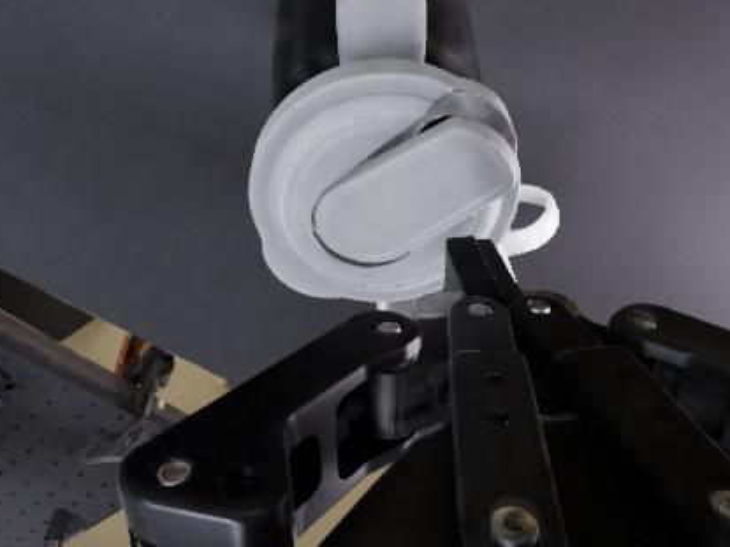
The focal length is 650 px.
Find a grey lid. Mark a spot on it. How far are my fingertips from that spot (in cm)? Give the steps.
Where the fingertips would meet: pixel (466, 272), depth ≈ 17.2 cm
Grey lid: pixel (428, 160), depth ≈ 18.4 cm
Ahead = object depth − fingertip depth = 18.4 − 17.2 = 1.2 cm
Right of the fingertips ≈ -0.9 cm
Down from the fingertips ≈ -3.2 cm
Straight-line distance = √(ahead² + right² + down²) = √(1.2² + (-0.9)² + (-3.2)²) = 3.5 cm
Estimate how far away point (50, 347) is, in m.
0.620
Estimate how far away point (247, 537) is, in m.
0.081
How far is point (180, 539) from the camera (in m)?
0.083
